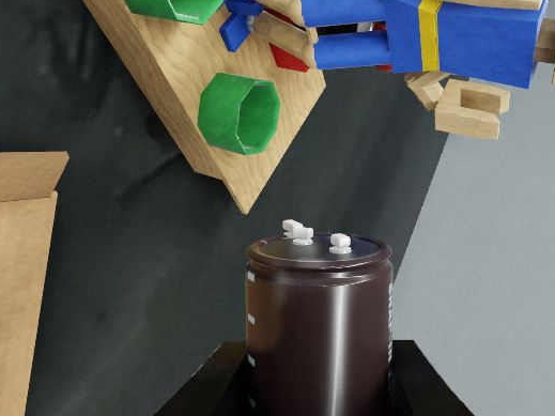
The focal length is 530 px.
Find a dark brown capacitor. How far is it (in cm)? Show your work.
Pixel: (311, 317)
Endpoints: (245, 318), (392, 318)
Size in the image = 392 - 245 = 147 px
Actual size: about 2.7 cm
Distance from the camera = focal length * actual size / size in the image = 530 * 2.7 / 147 = 9.7 cm
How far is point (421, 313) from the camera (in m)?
0.719
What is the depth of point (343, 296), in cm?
9.0
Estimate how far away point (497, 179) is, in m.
0.792
